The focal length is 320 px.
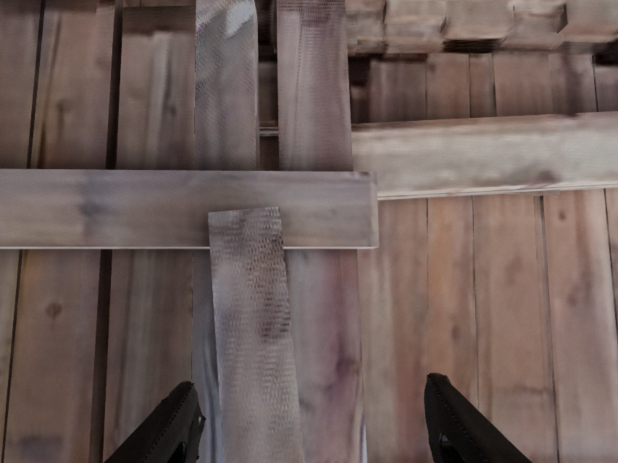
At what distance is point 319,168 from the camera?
241 millimetres

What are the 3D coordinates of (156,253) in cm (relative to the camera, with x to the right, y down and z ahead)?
(-10.7, 1.6, 22.7)

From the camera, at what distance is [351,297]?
0.750 ft

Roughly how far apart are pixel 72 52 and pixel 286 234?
220 millimetres

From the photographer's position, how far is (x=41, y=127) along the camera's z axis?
0.787ft

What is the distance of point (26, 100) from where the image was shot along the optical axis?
244 millimetres

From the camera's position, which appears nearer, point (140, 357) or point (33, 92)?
point (140, 357)

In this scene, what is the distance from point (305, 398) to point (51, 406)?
0.17 metres

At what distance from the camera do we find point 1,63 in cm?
24.8

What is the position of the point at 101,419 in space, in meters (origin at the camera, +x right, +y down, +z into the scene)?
(-0.144, 0.131, 0.225)

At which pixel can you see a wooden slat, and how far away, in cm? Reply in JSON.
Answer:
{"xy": [249, 414], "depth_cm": 16.6}

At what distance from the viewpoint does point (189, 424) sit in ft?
0.29

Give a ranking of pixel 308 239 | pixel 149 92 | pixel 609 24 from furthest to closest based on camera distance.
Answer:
pixel 609 24, pixel 149 92, pixel 308 239

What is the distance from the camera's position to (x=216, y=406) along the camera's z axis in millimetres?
214

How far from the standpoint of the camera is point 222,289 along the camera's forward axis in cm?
17.5

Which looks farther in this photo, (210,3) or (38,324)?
(210,3)

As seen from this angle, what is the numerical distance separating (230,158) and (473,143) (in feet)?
0.64

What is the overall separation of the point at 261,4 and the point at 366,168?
0.18 meters
